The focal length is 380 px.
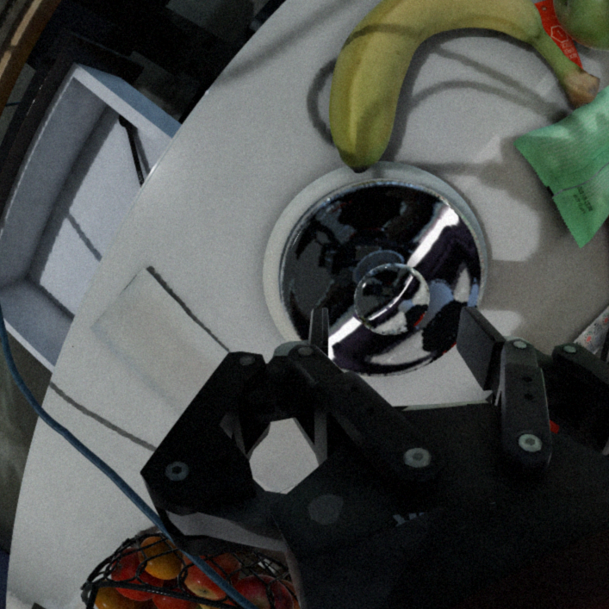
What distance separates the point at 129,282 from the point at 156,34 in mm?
775

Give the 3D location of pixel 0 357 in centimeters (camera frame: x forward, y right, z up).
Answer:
(137.7, -143.1, -27.1)

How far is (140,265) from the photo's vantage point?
10.37 inches

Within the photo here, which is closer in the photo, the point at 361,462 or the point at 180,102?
the point at 361,462

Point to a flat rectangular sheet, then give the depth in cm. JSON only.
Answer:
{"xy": [149, 332], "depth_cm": 28.1}

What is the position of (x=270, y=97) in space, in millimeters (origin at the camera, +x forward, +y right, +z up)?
(217, -25, 131)

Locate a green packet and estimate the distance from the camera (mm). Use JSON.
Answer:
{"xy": [595, 166], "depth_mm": 187}

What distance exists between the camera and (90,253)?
440 mm

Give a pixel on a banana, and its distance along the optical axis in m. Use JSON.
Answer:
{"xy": [425, 4], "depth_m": 0.160}

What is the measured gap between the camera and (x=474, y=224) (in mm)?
224

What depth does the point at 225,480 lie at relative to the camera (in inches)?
2.77

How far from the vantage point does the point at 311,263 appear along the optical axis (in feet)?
0.727

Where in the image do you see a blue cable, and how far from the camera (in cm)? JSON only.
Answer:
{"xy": [82, 450], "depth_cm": 28.2}

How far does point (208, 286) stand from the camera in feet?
0.873

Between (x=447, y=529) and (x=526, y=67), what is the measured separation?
0.928ft

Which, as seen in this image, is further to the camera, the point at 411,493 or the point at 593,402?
the point at 593,402

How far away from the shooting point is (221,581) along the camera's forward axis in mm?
253

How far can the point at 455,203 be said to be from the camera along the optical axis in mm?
219

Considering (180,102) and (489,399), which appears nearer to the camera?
(489,399)

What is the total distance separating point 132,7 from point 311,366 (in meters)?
0.826

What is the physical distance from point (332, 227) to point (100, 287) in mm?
191
